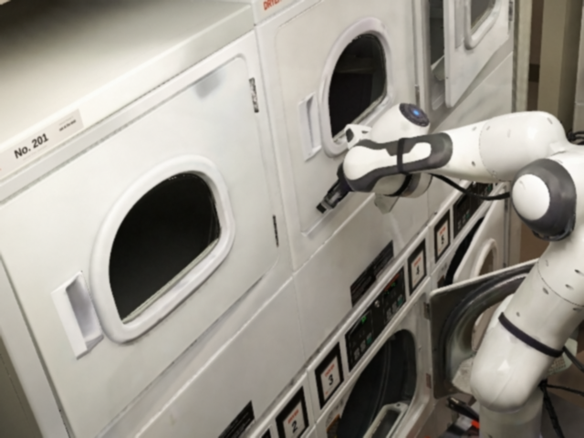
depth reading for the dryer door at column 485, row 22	7.7 ft
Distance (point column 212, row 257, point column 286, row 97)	1.2 ft
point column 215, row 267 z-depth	4.9 ft
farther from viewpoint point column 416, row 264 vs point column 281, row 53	point column 416, row 264
